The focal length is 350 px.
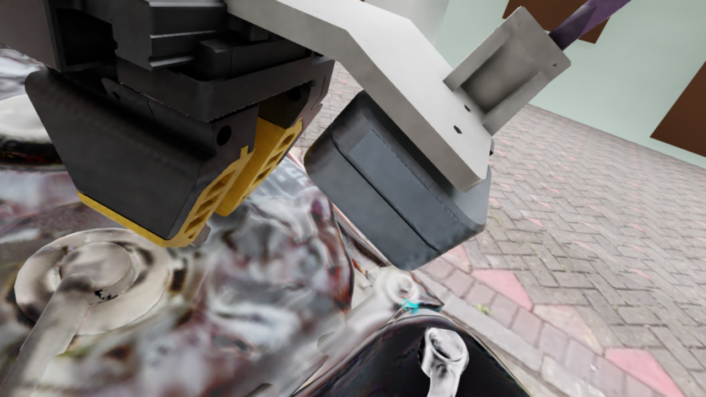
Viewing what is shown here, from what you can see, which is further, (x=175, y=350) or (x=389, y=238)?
(x=175, y=350)

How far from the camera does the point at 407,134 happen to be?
0.227 ft

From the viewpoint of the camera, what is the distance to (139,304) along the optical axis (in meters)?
0.13

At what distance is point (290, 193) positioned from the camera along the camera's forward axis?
0.20 metres

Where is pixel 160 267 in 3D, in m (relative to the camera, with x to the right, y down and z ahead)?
(-0.078, 0.028, 0.141)

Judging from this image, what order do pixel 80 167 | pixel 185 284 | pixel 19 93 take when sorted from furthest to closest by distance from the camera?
1. pixel 19 93
2. pixel 185 284
3. pixel 80 167

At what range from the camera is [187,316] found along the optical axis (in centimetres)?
12.9

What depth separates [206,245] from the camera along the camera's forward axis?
0.517ft

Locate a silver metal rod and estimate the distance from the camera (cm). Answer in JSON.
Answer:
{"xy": [452, 347], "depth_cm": 18.4}

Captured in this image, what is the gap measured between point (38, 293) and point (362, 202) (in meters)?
0.12

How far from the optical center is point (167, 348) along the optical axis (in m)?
0.12

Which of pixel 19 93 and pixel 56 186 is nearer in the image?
pixel 56 186

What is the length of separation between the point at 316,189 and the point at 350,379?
101mm

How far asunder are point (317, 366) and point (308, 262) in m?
0.05

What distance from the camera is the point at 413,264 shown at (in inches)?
3.34

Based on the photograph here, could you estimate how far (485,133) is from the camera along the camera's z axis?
0.09 m

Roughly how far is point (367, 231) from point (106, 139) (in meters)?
0.07

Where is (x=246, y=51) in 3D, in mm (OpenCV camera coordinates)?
(-24, -34, 80)
